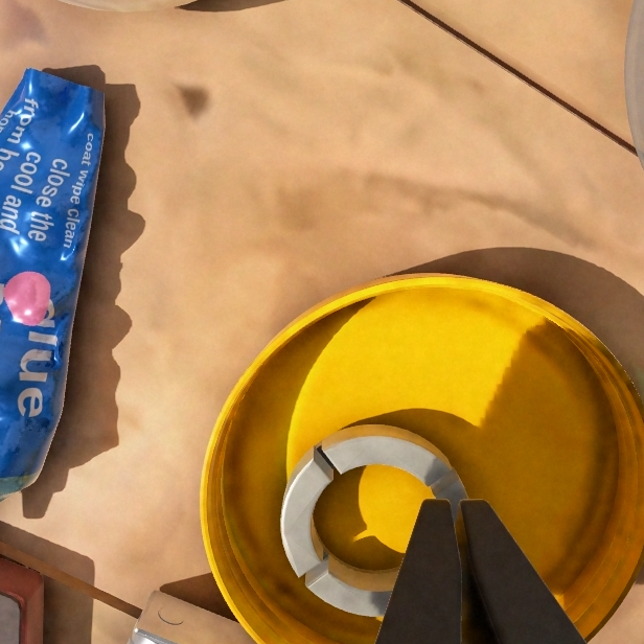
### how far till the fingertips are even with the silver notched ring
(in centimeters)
2.9 centimetres

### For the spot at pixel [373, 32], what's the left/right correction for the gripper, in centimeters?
1.1 centimetres left

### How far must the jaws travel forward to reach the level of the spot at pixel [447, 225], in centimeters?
6.2 centimetres

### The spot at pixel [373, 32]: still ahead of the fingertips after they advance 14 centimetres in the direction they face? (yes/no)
no

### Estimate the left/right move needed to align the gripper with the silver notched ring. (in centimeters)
0.2 centimetres left

